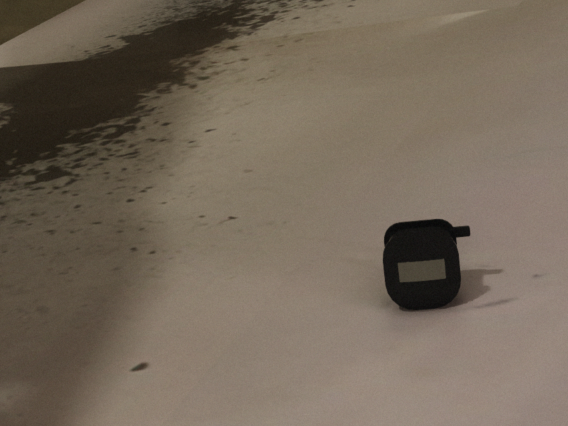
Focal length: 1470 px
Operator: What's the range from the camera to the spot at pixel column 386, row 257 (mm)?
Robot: about 567 mm
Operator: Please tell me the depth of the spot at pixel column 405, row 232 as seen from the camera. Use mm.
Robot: about 563 mm
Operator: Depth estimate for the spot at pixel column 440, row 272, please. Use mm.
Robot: about 565 mm
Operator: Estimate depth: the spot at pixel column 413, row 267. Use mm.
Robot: about 565 mm
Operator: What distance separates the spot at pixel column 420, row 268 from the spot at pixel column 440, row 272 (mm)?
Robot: about 8 mm
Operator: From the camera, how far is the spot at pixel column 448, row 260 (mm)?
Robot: about 565 mm
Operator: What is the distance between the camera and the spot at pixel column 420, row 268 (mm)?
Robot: about 565 mm
